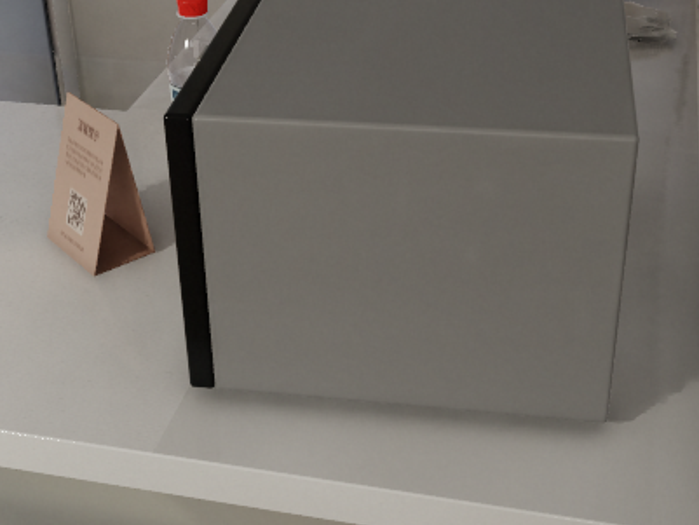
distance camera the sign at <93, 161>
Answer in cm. about 119.2 cm
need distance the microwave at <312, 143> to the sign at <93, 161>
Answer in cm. about 36.5 cm
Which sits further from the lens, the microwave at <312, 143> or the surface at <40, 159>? the surface at <40, 159>
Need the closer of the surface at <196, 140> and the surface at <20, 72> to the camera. the surface at <196, 140>
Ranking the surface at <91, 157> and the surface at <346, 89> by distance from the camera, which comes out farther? the surface at <91, 157>
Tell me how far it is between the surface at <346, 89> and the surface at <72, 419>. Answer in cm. about 35.5 cm
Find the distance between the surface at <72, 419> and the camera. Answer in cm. about 102.5 cm
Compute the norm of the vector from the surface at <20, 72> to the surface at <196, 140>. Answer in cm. about 214.7 cm
